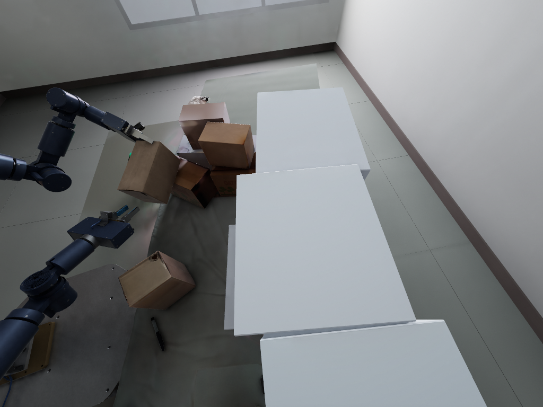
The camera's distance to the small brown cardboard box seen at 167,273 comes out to 643 mm.
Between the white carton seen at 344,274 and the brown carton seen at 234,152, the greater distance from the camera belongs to the brown carton.
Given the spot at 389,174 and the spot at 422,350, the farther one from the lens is the spot at 389,174.
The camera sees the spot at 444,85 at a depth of 1342 mm.
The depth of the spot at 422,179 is 1614 mm.
